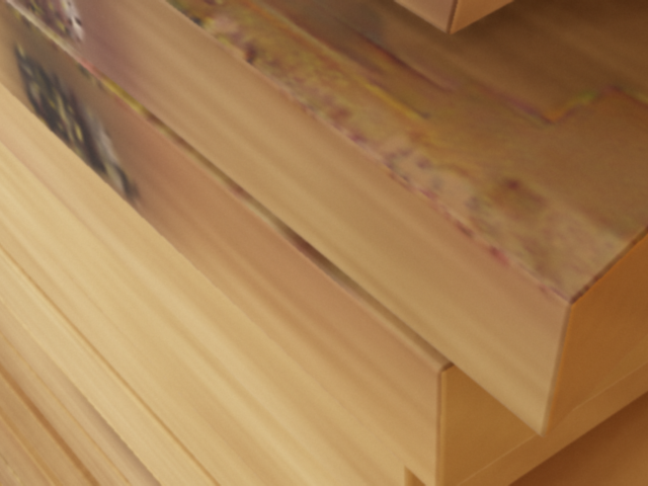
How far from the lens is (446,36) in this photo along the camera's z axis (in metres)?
0.363

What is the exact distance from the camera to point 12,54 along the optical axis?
19.61 inches

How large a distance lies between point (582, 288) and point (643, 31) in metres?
0.098

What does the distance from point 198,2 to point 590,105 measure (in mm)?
118

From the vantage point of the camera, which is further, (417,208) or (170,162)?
(170,162)

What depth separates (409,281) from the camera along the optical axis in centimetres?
33.8

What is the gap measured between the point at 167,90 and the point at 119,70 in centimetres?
3.0

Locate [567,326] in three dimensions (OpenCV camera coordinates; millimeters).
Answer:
(53, 18, 293)

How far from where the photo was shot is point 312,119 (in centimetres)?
34.6

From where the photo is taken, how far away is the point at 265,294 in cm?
40.2

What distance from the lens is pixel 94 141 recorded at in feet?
1.528

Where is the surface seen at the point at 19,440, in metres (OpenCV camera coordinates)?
(-0.189, 0.123, 0.840)

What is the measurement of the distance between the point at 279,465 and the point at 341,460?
5.9 centimetres

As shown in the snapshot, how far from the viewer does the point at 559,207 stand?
0.311 metres

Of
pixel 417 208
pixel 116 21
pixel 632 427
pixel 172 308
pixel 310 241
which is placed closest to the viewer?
pixel 417 208

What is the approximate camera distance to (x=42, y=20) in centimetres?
46.6

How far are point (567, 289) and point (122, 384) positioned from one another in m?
0.349

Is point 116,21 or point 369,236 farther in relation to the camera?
point 116,21

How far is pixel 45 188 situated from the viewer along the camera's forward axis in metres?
0.561

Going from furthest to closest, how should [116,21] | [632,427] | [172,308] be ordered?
[172,308] > [632,427] > [116,21]

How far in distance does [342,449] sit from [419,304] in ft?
0.304

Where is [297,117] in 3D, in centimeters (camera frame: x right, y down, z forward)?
(-0.7, -3.3, 35.2)
